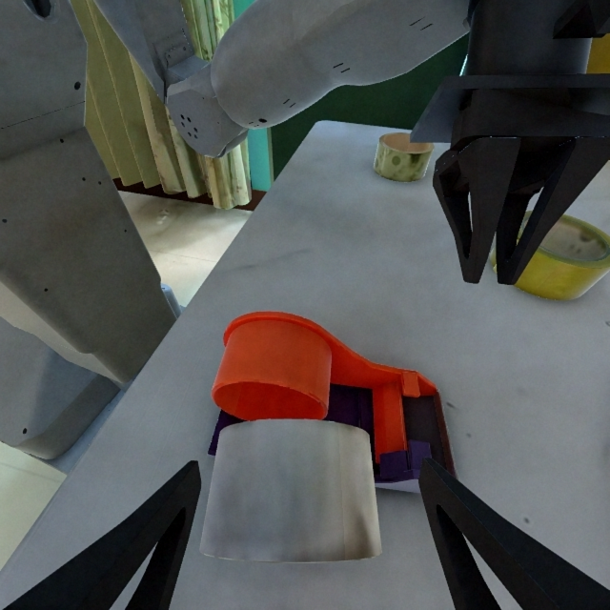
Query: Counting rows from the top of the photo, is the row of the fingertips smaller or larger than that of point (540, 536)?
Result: smaller
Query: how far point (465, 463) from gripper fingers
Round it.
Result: about 15cm
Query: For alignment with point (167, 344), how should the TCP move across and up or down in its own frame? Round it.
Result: left: 13cm and down: 2cm
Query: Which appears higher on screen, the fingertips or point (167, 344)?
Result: point (167, 344)
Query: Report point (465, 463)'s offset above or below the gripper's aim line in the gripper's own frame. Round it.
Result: down: 7cm
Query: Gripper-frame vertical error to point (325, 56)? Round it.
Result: up: 22cm
